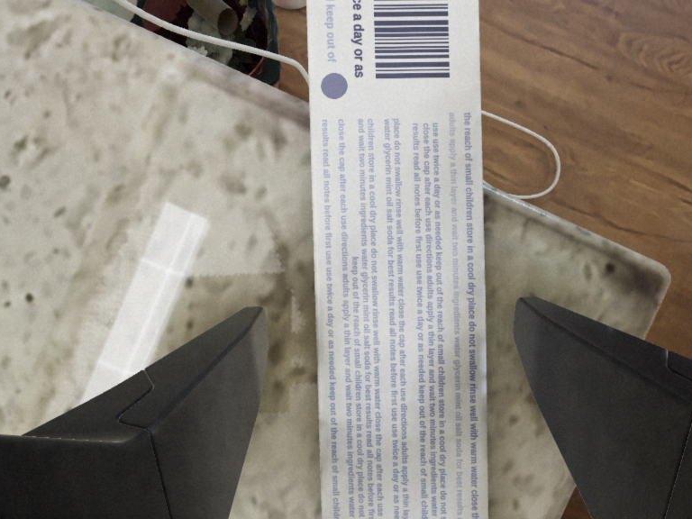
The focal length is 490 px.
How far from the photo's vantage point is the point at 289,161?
0.125 metres

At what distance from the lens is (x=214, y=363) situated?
78mm

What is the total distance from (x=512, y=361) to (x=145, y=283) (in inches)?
3.84

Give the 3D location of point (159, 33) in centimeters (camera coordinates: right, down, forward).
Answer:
(-30.3, -36.8, 80.4)

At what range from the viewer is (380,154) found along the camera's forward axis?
96 mm

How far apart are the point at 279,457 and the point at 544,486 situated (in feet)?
0.232

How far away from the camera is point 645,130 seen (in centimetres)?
96.3

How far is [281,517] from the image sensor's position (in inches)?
5.09

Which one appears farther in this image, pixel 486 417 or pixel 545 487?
pixel 545 487

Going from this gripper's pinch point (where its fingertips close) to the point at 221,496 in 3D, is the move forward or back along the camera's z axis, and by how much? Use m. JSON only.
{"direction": "back", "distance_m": 0.030}

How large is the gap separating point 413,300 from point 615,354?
37 millimetres

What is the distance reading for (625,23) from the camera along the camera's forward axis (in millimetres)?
955

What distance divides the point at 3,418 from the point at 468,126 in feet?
0.446

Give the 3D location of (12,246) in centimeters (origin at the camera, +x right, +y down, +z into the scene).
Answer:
(-8.5, -0.3, 12.7)

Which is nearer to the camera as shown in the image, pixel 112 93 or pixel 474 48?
pixel 474 48

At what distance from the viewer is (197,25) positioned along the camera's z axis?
765mm

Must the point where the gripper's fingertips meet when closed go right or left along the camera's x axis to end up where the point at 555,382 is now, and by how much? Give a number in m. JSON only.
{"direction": "right", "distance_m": 0.029}

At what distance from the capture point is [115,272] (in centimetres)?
12.7

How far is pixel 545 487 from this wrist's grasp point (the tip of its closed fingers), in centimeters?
6.5

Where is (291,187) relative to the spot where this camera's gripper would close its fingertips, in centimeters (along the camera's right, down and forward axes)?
(-2.4, -3.3, 1.5)

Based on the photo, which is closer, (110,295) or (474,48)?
(474,48)

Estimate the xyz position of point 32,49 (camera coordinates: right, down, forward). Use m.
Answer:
(-0.079, -0.053, 0.125)

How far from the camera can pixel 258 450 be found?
129 mm

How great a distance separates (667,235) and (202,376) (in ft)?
3.684

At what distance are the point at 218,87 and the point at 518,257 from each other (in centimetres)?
8.8
